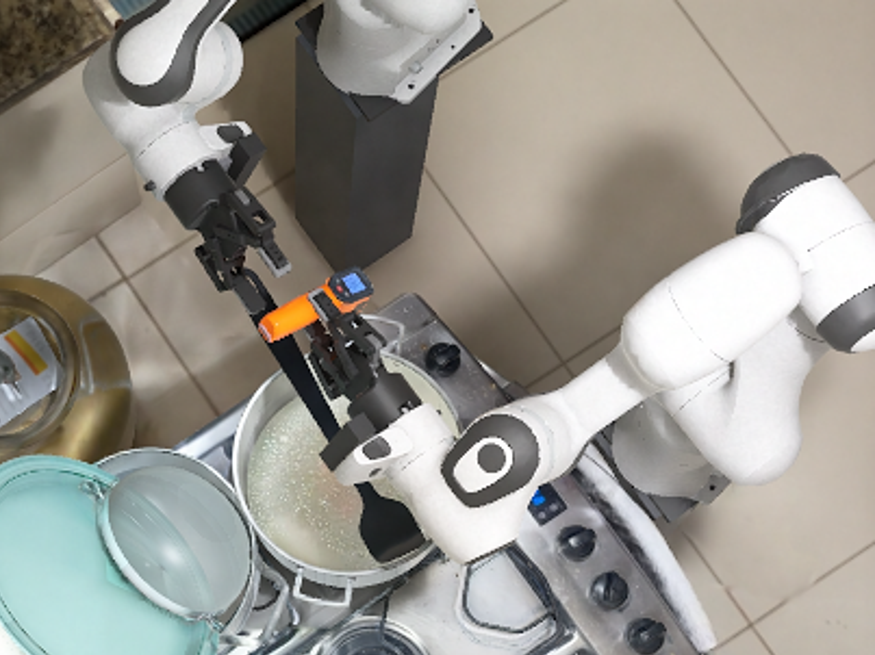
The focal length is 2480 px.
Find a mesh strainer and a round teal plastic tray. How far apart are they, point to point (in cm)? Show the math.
Mesh strainer: pixel (181, 523), depth ≈ 289.4 cm
Round teal plastic tray: pixel (51, 530), depth ≈ 288.2 cm
Difference in the image plane ≈ 15.2 cm
Depth difference = 289.4 - 288.2 = 1.2 cm
Distance = √(difference in the image plane² + depth difference²) = √(15.2² + 1.2²) = 15.2 cm
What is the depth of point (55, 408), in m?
3.619
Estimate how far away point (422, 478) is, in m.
2.685
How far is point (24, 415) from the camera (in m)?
3.691
